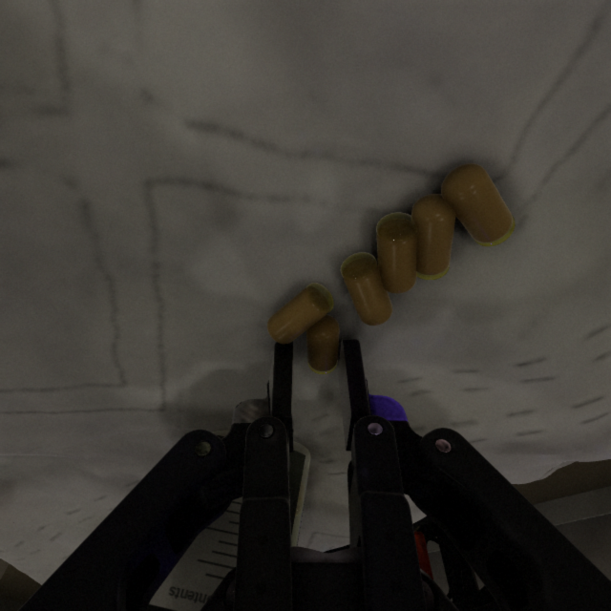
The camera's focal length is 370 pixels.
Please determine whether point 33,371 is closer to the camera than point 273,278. No
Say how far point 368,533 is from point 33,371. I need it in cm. Approx. 14.5 cm
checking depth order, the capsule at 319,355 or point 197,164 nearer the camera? Point 197,164
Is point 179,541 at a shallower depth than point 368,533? No
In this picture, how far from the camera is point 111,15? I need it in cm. Approx. 8.2 cm
